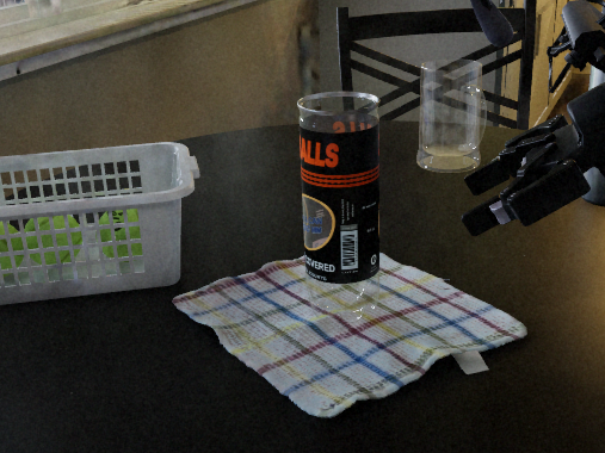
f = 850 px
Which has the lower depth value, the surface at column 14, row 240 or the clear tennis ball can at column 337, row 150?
the clear tennis ball can at column 337, row 150
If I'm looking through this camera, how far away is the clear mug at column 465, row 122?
1233 mm
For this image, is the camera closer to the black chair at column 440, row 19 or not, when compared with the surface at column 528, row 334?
no
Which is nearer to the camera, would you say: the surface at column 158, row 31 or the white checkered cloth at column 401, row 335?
the white checkered cloth at column 401, row 335
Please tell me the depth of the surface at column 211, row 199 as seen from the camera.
1192 mm
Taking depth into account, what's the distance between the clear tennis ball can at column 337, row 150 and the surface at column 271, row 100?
1952 mm
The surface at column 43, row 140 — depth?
1718 mm
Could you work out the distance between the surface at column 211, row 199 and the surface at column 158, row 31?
987 mm
